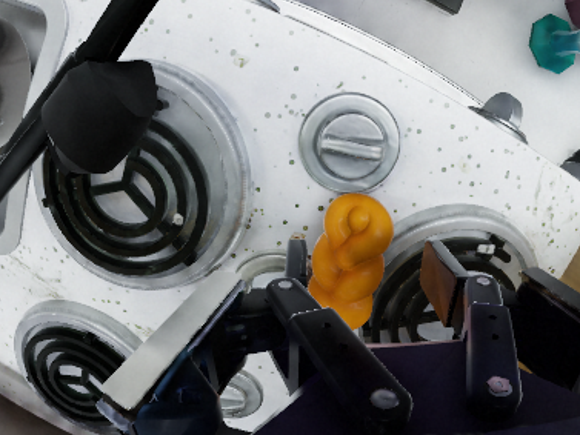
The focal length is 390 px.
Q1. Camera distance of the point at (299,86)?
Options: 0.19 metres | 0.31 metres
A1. 0.19 metres

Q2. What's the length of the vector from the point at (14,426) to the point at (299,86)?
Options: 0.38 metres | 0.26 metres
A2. 0.38 metres

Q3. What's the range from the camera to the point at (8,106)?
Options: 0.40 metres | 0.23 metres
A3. 0.23 metres

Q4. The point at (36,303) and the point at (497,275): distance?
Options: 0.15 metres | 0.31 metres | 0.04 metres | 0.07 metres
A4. 0.31 metres

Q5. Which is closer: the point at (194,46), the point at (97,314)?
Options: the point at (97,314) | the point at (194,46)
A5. the point at (194,46)

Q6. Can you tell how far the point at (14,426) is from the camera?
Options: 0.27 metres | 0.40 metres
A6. 0.27 metres

